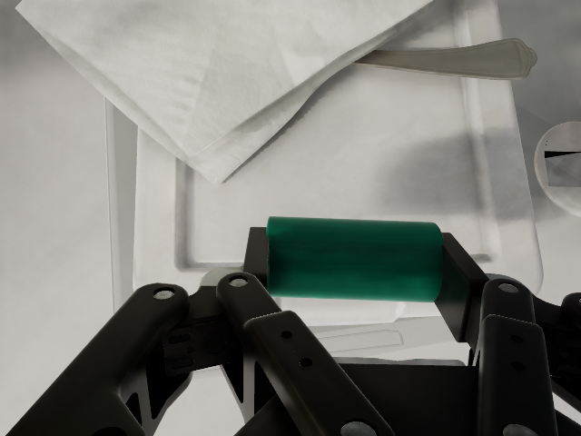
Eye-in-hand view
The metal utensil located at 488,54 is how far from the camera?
About 24.5 centimetres
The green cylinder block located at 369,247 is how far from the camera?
About 15.1 centimetres
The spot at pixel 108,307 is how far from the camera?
About 32.2 centimetres
